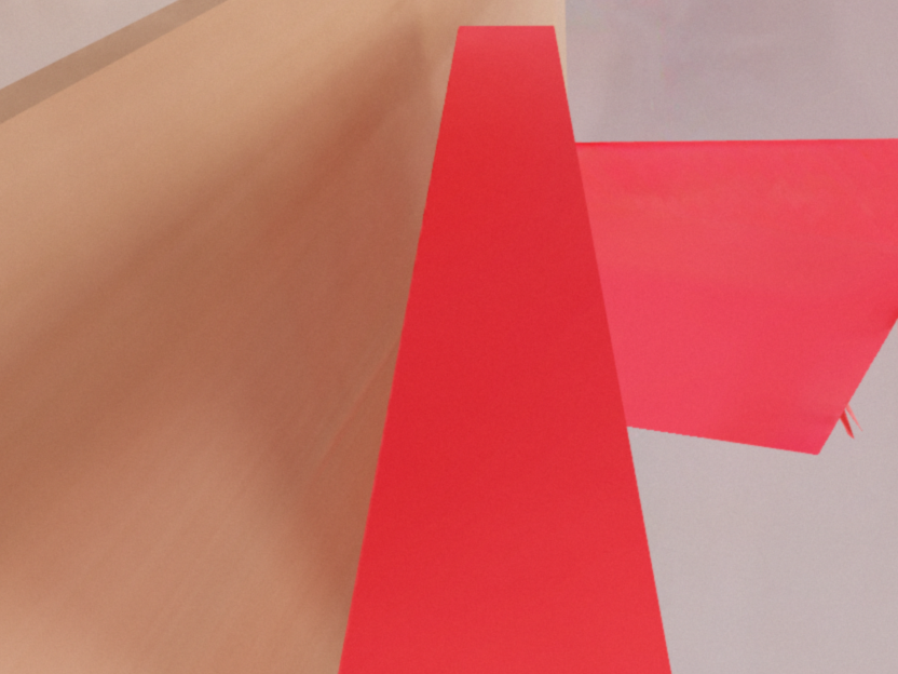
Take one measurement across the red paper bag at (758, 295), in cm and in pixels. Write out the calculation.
Real size ~ 32.1 cm
Opposite edges: (757, 140), (760, 445)
Apparent size = sqrt((760 - 757)**2 + (445 - 140)**2) = 305 px
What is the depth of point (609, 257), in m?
0.517
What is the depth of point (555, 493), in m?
0.087
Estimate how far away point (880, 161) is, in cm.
45.7
